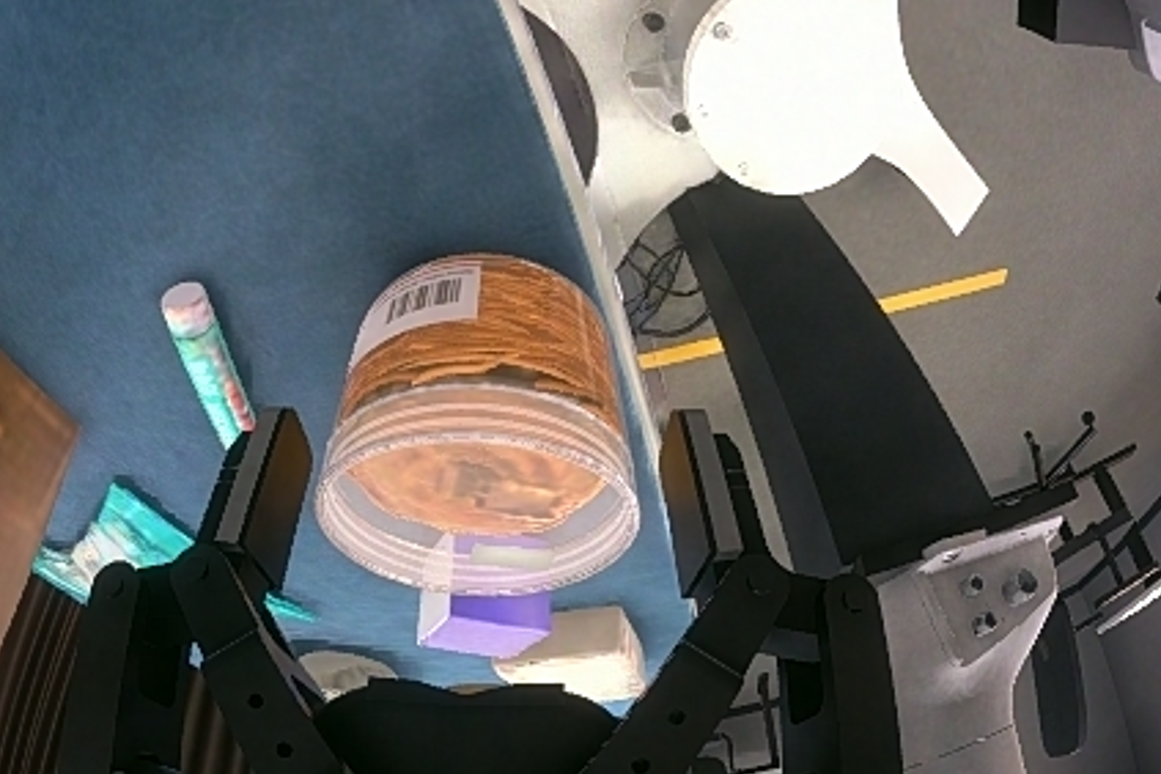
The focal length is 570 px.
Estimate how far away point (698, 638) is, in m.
0.081
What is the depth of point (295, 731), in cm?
6.5
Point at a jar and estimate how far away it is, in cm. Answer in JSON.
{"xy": [413, 344], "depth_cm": 13.3}
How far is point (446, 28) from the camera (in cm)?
11.8
